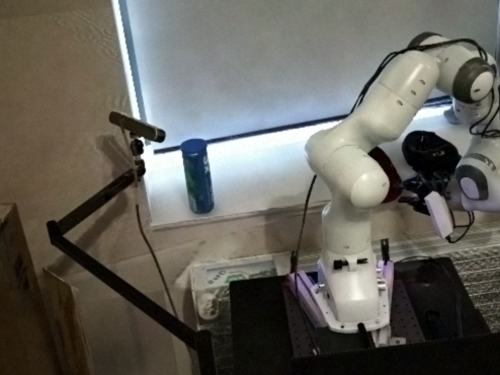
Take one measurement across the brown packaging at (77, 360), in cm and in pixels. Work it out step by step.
True span ≈ 7.5 cm
Opposite edges: (65, 363), (91, 357)
Span in the image = √((91 - 65)² + (363 - 357)²) = 27 px
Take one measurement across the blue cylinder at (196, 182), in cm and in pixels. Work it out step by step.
True span ≈ 7.2 cm
Opposite edges: (186, 184), (211, 180)
Span in the image = √((211 - 186)² + (184 - 180)²) = 25 px
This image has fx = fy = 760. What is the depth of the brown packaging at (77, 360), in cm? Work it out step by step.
Distance = focal length · true span / span in the image = 760 · 7.5 / 27 = 211.1 cm
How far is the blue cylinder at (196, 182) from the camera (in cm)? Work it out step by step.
Distance = focal length · true span / span in the image = 760 · 7.2 / 25 = 218.9 cm
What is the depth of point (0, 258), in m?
1.839
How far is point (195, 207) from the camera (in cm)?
220.8
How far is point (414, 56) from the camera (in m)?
1.620
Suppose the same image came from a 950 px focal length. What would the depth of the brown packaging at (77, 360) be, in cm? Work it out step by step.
Distance = focal length · true span / span in the image = 950 · 7.5 / 27 = 263.9 cm
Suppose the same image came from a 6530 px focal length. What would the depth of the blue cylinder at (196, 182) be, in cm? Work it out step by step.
Distance = focal length · true span / span in the image = 6530 · 7.2 / 25 = 1880.6 cm
